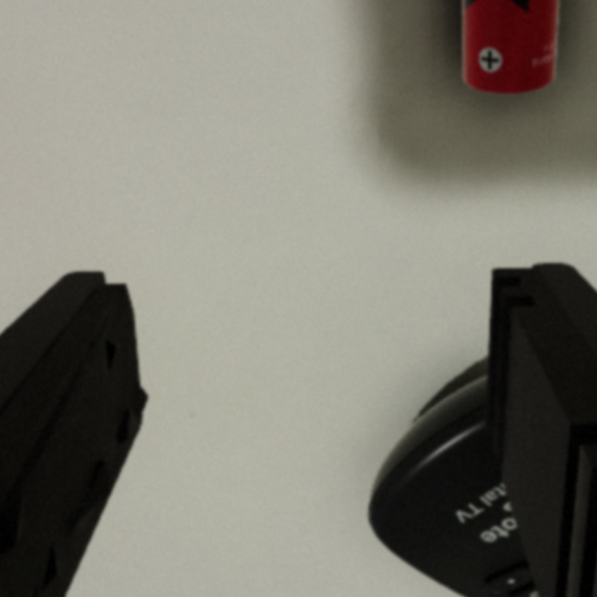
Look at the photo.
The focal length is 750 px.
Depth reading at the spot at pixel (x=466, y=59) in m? 0.110
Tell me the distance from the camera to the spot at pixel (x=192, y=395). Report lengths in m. 0.162
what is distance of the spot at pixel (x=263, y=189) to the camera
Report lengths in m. 0.134
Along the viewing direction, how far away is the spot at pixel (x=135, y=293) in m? 0.147
